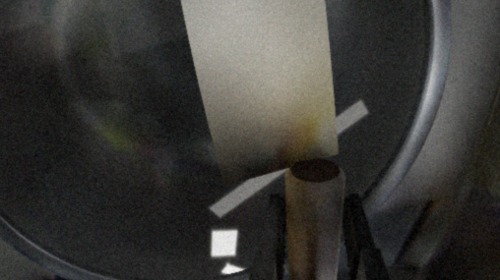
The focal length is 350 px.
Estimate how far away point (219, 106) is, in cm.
13.6
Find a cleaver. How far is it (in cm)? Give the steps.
Position in the image: (283, 69)
Edge pixels: (203, 104), (333, 87)
Apparent size = √((333 - 203)² + (104 - 87)²) = 131 px
Actual size ≈ 5.5 cm
Distance from the camera = focal length × actual size / apparent size = 350 × 5.5 / 131 = 14.7 cm
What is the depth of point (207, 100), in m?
0.133
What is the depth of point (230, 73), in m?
0.131
